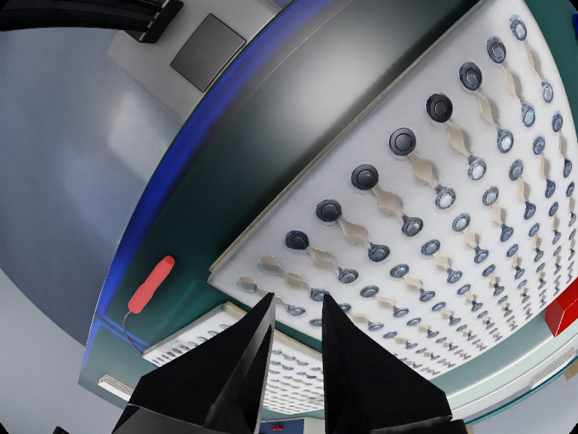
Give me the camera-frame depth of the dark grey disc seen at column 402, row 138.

That's 88 millimetres.

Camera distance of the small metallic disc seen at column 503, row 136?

Close to 80 millimetres.

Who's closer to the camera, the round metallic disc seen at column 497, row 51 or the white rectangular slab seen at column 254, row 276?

The round metallic disc is nearer the lens.

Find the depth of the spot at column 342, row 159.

Estimated at 96 millimetres.

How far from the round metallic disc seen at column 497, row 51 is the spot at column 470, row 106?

About 32 millimetres, straight-line.

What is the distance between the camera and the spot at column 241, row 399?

It's 75 millimetres away.

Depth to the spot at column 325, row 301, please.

It's roughly 97 millimetres from the lens.

